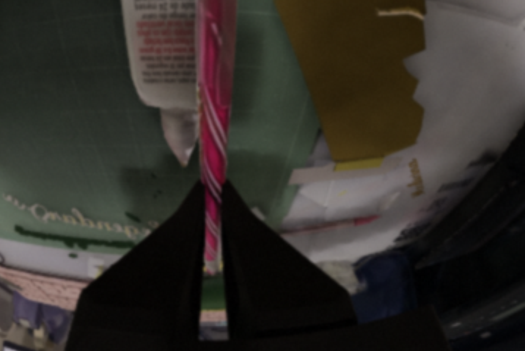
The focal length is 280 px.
Q1. How far to the left or right of where the gripper is pointing is the pink keyboard at (37, 282) in centimeters? Positive means right.
A1. -27.2

Q2. In order to align with the white paper sheets at (470, 62), should the arm translate left or right?
A2. right

Q3. aligned with the gold sheet at (338, 40) within 4 centimeters? Answer yes or no.
A3. no

Q4. What's the distance to the gold sheet at (338, 40) from the camera position in centimeters?
A4. 11.1

Q5. How far ahead along the tool axis is the pink keyboard at (37, 282) from the TCP in centimeters?
A5. 8.1

